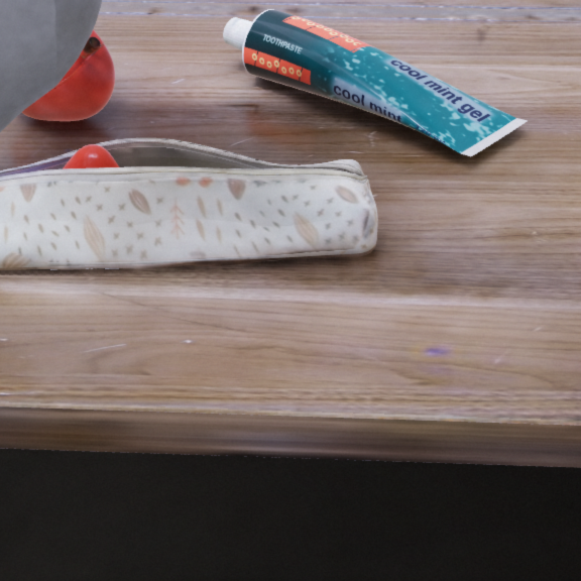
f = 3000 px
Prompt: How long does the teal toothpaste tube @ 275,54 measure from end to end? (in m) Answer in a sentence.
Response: The estimate for the length of the teal toothpaste tube @ 275,54 is 0.16m.

